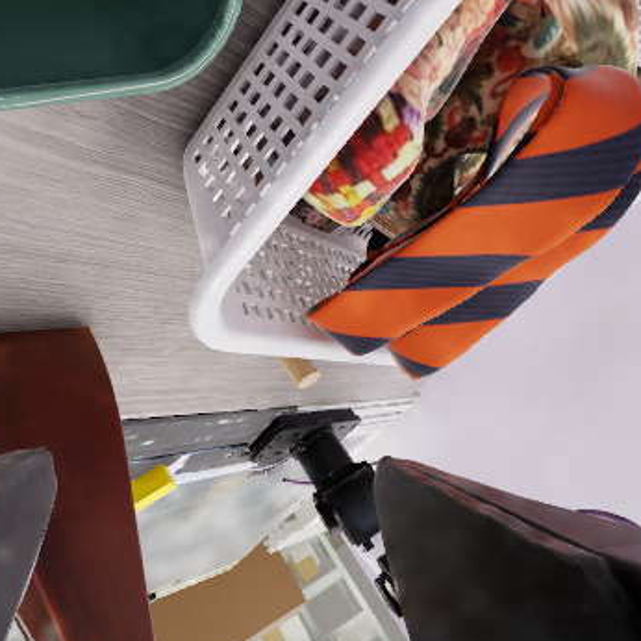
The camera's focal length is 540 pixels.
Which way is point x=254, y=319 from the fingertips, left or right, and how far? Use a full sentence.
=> To line the gripper up with point x=254, y=319, it needs to move 0.5 inches right.
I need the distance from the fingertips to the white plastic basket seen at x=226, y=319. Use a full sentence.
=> The gap from the gripper tips to the white plastic basket seen at x=226, y=319 is around 6.0 inches.
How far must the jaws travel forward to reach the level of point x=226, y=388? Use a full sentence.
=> Point x=226, y=388 lies ahead of the gripper tips, along the gripper axis, by 12.9 inches.
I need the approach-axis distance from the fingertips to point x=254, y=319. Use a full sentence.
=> Moving straight along its axis, the tool tip reaches the level of point x=254, y=319 after 6.0 inches.
